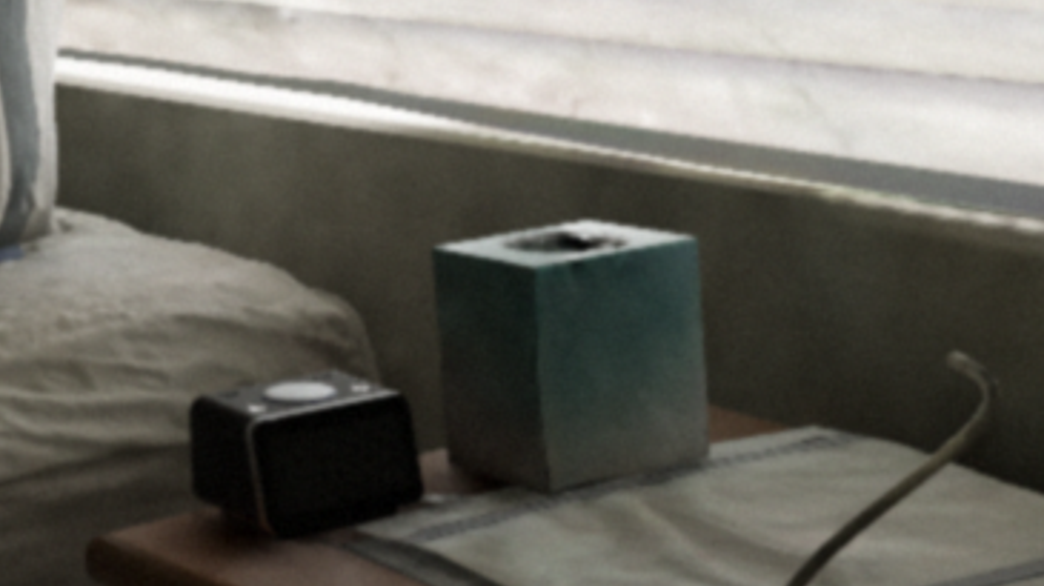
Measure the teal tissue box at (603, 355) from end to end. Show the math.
Actual span ≈ 15.4 cm
Edges: (440, 368), (703, 348)
Apparent span = sqrt((703 - 440)^2 + (368 - 348)^2) = 264 px
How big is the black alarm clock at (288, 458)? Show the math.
Actual span ≈ 12.4 cm
Edges: (191, 477), (414, 435)
Apparent span = sqrt((414 - 191)^2 + (477 - 435)^2) = 227 px
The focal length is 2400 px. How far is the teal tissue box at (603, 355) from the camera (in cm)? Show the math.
Distance from the camera = focal length * actual span / apparent span = 2400 * 15.4 / 264 = 140.0 cm
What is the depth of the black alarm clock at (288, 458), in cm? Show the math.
Distance from the camera = focal length * actual span / apparent span = 2400 * 12.4 / 227 = 131.1 cm
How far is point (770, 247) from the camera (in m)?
1.581
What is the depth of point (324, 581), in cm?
121.5
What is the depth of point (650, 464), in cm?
136.8
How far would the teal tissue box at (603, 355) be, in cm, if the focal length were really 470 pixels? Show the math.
Distance from the camera = focal length * actual span / apparent span = 470 * 15.4 / 264 = 27.4 cm
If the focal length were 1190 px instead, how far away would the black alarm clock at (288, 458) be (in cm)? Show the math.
Distance from the camera = focal length * actual span / apparent span = 1190 * 12.4 / 227 = 65.0 cm
